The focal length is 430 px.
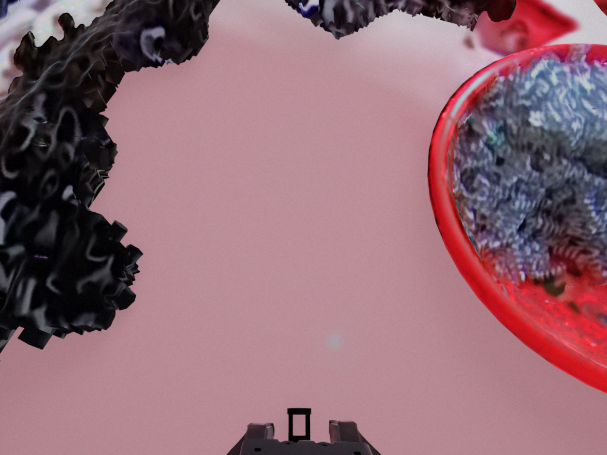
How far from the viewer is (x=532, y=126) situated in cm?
25.4

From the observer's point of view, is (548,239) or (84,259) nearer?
(84,259)

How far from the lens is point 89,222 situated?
223mm

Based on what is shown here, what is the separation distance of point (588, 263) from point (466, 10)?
204 mm

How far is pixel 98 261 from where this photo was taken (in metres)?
0.21

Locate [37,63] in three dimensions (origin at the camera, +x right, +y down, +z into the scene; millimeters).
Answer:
(-189, -116, 297)

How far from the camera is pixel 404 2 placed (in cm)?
32.8

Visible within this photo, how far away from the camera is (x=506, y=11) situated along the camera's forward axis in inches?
12.72

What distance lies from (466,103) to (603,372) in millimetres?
163

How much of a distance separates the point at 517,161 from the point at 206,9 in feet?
0.76

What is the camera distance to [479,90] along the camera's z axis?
275mm

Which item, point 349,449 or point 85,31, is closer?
point 349,449

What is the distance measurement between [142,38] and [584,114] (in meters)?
0.28

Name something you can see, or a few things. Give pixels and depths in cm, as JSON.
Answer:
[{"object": "black block", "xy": [305, 411], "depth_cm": 20.1}]

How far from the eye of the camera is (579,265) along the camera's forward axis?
0.24m

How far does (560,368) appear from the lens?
0.20m

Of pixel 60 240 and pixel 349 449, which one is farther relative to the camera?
pixel 60 240

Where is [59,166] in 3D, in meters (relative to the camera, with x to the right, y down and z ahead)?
(-0.133, -0.033, 0.230)
